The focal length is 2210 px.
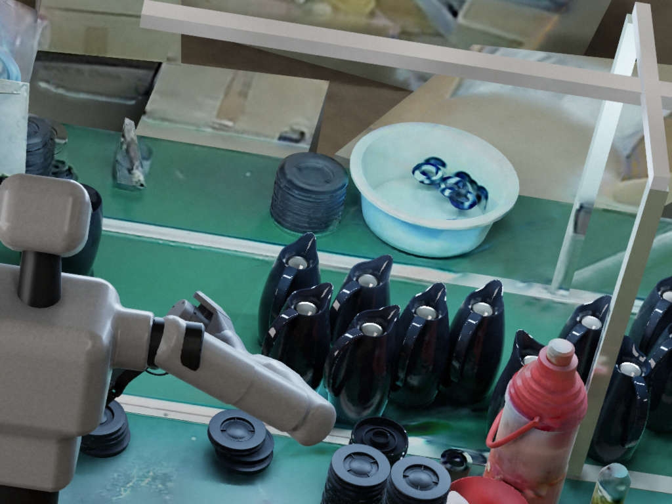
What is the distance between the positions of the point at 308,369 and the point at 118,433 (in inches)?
15.99

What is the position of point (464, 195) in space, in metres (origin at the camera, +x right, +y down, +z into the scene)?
(0.288, -0.127, 4.956)

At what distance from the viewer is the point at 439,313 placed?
4.39 metres

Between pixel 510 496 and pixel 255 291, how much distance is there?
2.606 feet

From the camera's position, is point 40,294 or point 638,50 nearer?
point 40,294

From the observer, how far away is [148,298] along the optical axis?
460.8 cm

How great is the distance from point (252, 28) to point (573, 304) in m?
1.10

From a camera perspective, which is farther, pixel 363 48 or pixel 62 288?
pixel 363 48

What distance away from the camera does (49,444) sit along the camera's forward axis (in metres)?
3.71

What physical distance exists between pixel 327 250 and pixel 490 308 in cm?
52.9

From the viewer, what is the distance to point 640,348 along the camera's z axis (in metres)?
4.52

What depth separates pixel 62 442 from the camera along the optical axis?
3713mm

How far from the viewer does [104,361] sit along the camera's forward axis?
141.08 inches

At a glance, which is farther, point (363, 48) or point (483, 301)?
point (483, 301)

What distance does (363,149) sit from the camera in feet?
16.10

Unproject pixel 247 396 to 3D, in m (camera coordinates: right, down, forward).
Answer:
(-0.148, 0.242, 3.706)

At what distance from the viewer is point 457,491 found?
4199mm
